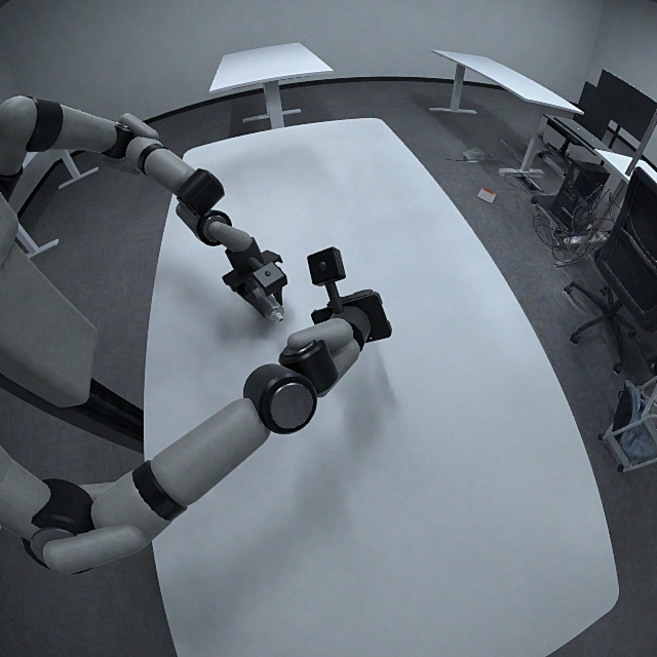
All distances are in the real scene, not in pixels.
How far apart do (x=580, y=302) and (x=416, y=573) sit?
197.8 centimetres

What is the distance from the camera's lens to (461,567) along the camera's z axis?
0.372 m

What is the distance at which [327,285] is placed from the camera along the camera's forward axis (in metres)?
0.408

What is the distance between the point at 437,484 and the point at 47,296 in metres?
0.705

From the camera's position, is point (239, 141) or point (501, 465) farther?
point (239, 141)

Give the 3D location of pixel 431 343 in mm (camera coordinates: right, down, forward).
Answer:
(193, 28, 578)

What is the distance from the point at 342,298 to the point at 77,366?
47.3 cm

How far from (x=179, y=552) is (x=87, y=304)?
201.2 cm

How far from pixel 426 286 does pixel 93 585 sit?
6.227ft

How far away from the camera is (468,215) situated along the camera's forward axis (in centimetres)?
199.6

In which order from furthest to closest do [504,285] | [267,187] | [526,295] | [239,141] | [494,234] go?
[494,234] > [526,295] > [239,141] > [267,187] > [504,285]

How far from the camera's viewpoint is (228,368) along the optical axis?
22.43 inches

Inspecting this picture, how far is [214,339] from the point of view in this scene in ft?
1.977

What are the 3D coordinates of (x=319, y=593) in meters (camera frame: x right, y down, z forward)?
(-0.013, 0.399, 0.367)

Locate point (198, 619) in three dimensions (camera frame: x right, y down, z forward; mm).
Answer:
(-209, 469, 334)

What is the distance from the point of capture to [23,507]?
156mm

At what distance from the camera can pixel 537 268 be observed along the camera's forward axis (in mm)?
1737

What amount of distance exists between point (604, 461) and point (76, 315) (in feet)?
6.840

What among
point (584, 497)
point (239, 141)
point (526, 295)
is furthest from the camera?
point (526, 295)

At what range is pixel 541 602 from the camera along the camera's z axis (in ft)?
1.022

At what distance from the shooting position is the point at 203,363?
1.888 ft
